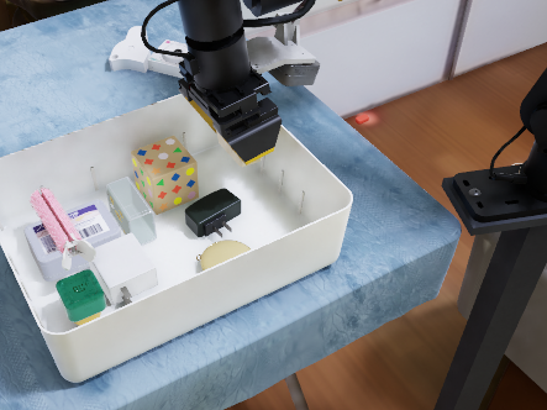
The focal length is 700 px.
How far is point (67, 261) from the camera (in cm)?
69.7
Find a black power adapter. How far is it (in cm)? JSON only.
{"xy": [217, 215], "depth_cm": 76.3}
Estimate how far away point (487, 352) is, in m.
0.971
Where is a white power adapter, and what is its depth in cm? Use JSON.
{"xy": [124, 277], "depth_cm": 69.7}
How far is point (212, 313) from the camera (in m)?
0.675
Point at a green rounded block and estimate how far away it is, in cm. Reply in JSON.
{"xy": [89, 293], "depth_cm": 67.1}
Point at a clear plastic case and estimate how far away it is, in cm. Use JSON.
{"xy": [136, 210], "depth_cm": 73.9}
